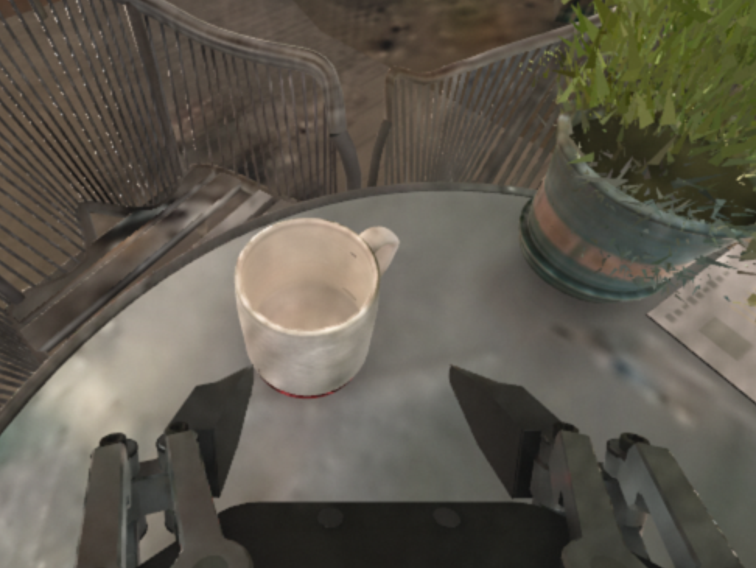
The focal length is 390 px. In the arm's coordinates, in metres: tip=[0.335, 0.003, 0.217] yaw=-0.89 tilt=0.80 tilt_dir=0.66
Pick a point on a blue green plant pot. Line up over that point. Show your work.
Blue green plant pot: at (657, 196)
Where the gripper would land: (333, 439)
Error right in the picture ≈ 0.226 m
Error up in the picture ≈ 0.145 m
Picture right, in the arm's axes = (cos(yaw), sin(yaw)) = (cos(-0.89), sin(-0.89)) = (0.629, -0.777)
Picture up, in the arm's axes = (-sin(yaw), cos(yaw)) = (0.777, 0.629)
Move = error right * picture right + error up * picture up = 0.226 * (0.629, -0.777) + 0.145 * (0.777, 0.629) = (0.255, -0.084) m
Goal = tip + move = (0.335, 0.003) + (0.255, -0.084) = (0.590, -0.081) m
Length of the move = sqrt(0.255^2 + (-0.084)^2) = 0.268 m
Lined up before the move (within 0.02 m)? 0.268 >= 0.02, so no
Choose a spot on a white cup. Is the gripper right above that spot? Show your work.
White cup: at (288, 284)
Where the gripper would land: (333, 439)
Error right in the picture ≈ -0.035 m
Error up in the picture ≈ 0.114 m
Picture right, in the arm's axes = (cos(yaw), sin(yaw)) = (cos(-0.89), sin(-0.89)) = (0.629, -0.777)
Picture up, in the arm's axes = (-sin(yaw), cos(yaw)) = (0.777, 0.629)
Move = error right * picture right + error up * picture up = -0.035 * (0.629, -0.777) + 0.114 * (0.777, 0.629) = (0.067, 0.099) m
Goal = tip + move = (0.335, 0.003) + (0.067, 0.099) = (0.402, 0.102) m
Length of the move = sqrt(0.067^2 + 0.099^2) = 0.120 m
Lined up (within 0.02 m)? 0.120 >= 0.02, so no
